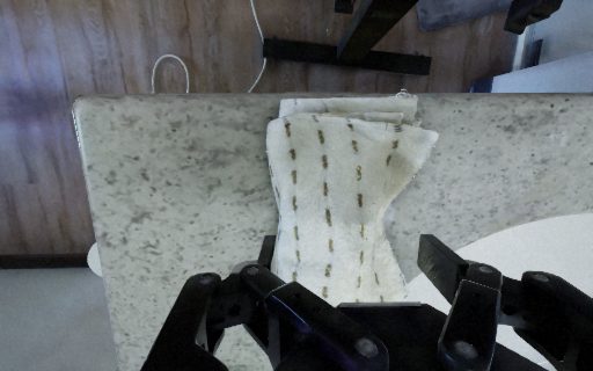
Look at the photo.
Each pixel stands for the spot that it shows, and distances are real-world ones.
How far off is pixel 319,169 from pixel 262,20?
Around 98.9 cm, point to point.
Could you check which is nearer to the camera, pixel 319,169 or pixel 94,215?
That's pixel 319,169.
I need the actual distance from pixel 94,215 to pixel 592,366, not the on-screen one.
About 29.3 cm apart.
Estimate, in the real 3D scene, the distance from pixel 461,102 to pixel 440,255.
approx 13.0 cm
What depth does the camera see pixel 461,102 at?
It's roughly 19.4 cm from the lens.
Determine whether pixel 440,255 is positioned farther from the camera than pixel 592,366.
Yes
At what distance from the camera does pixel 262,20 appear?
94.1 cm or so.
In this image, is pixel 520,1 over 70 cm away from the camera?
No
